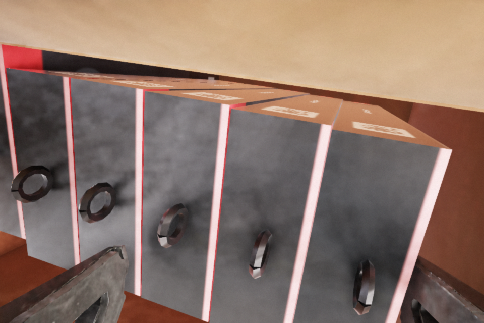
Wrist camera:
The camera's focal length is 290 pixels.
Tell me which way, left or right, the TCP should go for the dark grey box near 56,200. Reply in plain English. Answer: The side of the gripper that the dark grey box near 56,200 is on is the left.
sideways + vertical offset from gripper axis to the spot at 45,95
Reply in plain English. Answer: To center the spot at 45,95 on the tool axis, the gripper moves 7.4 cm to the left and 4.8 cm up.
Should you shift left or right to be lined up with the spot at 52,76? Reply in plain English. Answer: Relative to my fingers, the spot at 52,76 is on my left.
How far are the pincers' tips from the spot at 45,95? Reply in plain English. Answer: From the fingertips, the distance to the spot at 45,95 comes to 9.2 cm.
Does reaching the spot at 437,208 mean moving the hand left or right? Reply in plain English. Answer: Compared with the jaws, the spot at 437,208 is off to the right.
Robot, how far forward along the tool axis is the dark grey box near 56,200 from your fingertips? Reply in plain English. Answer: Along the tool axis, the dark grey box near 56,200 sits beyond the tool tip by 1.9 cm.
